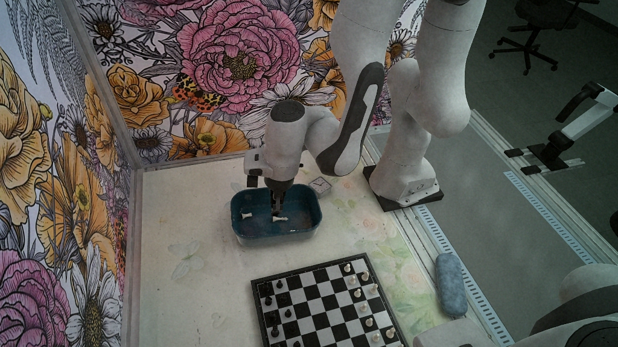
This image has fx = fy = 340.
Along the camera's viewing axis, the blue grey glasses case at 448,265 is 884 millimetres out.
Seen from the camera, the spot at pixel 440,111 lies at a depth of 749 millimetres.
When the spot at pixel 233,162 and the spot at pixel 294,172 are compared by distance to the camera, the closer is the spot at pixel 294,172.
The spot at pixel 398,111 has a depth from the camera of 881 millimetres.
